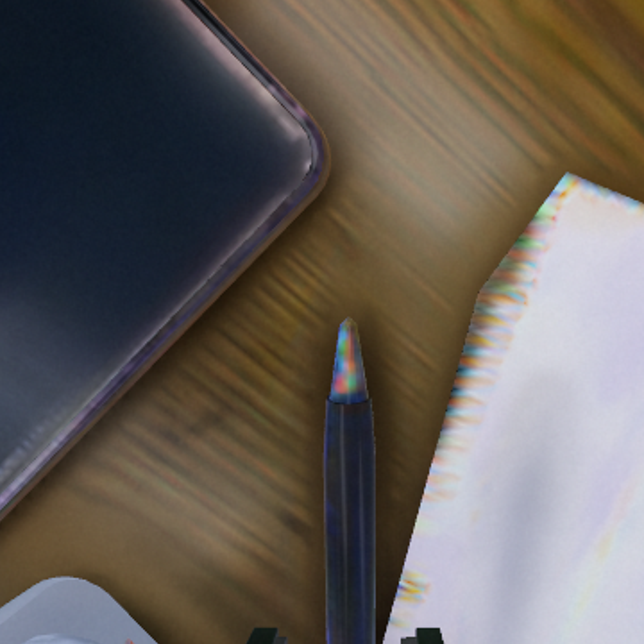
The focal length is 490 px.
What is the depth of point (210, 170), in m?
0.099
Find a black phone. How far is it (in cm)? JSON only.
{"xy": [95, 106], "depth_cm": 9.7}
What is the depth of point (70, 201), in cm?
10.0
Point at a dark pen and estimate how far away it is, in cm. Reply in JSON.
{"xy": [353, 607], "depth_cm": 11.4}
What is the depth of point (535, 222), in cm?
10.9
